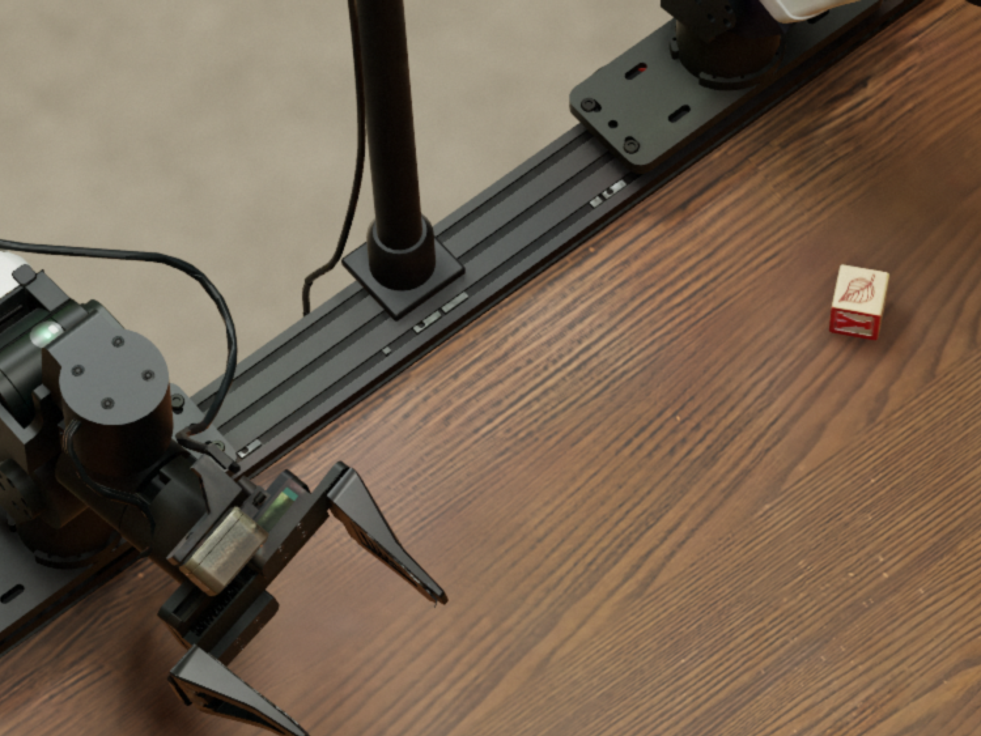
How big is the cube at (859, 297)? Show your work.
Physical size ≈ 4.1 cm
Endpoints: (852, 335), (865, 268)
Size in the image = √((865 − 852)² + (335 − 268)²) = 68 px
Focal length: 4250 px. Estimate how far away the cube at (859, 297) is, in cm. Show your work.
Distance = focal length × physical size / size in the image = 4250 × 4.1 / 68 = 256.2 cm
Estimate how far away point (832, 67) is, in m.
2.611
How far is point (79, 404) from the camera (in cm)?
216.5
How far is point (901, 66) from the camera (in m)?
2.609
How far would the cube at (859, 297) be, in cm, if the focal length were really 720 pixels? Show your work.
Distance = focal length × physical size / size in the image = 720 × 4.1 / 68 = 43.4 cm
